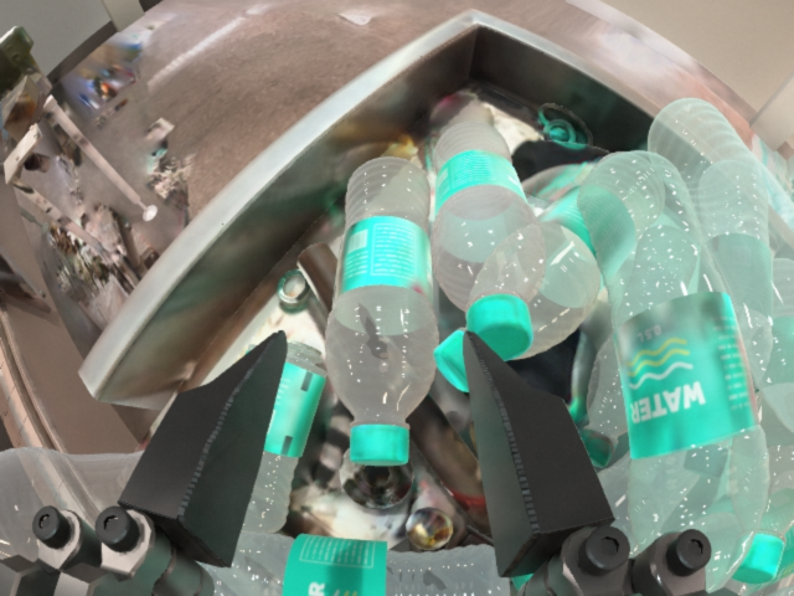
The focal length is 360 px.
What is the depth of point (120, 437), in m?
0.297
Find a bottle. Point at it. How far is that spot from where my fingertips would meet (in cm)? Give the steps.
Where the fingertips would meet: pixel (373, 339), depth ≈ 9.4 cm
Bottle: pixel (381, 354), depth ≈ 17.3 cm
Forward = object depth − fingertip depth = 17.3 − 9.4 = 7.9 cm
Right of the fingertips ≈ -0.1 cm
Down from the fingertips ≈ 1.7 cm
Straight-line distance = √(forward² + right² + down²) = √(7.9² + (-0.1)² + 1.7²) = 8.1 cm
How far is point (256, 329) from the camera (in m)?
0.274
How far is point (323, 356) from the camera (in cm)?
26.8
